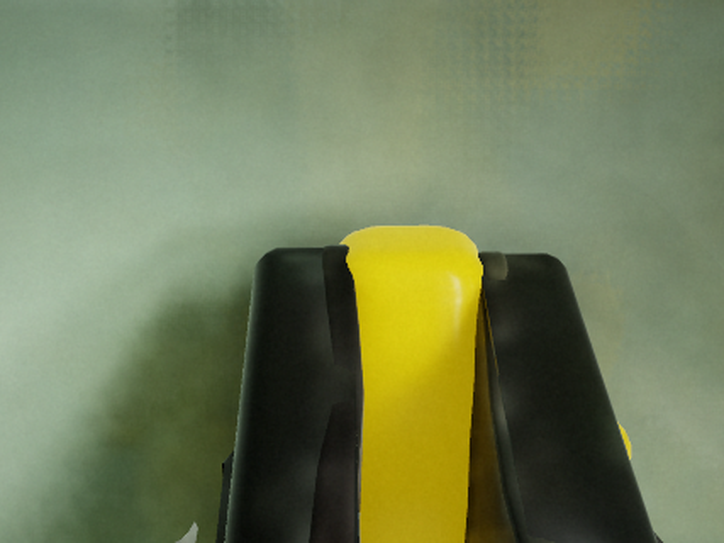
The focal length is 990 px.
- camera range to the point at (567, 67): 7.5 cm
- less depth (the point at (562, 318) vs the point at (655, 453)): the point at (562, 318)
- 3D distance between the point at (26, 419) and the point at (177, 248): 2.1 cm
